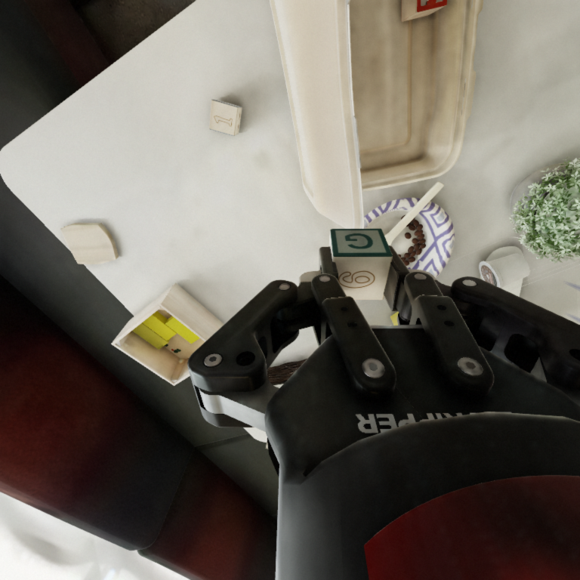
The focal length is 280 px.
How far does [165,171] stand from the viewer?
383 millimetres

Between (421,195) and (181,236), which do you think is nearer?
(421,195)

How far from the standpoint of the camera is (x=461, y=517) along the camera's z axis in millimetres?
33

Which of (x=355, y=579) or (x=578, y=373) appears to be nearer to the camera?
(x=355, y=579)

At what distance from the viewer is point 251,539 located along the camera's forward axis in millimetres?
1403

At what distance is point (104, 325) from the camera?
85.8cm

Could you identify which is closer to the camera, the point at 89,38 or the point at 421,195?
the point at 421,195

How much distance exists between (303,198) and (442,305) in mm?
331

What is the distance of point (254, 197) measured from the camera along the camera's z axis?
40.0 cm

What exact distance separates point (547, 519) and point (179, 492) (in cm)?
140.1

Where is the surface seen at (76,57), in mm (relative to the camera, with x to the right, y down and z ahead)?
(-528, -577, 705)

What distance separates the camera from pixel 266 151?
0.368 meters

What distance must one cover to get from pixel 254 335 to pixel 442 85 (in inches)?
14.54

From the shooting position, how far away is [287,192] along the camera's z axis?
0.396 meters

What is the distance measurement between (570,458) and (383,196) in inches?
15.82

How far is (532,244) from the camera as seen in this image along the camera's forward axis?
35.2cm

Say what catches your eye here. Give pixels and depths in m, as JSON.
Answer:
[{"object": "patterned bowl", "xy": [436, 239], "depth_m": 0.409}, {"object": "green potted plant", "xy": [545, 192], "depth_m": 0.331}, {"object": "cream spoon", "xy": [426, 201], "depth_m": 0.356}, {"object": "light tan wooden block", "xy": [100, 246], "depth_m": 0.435}]

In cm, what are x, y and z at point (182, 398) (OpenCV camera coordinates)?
(-39.4, 39.7, 104.3)
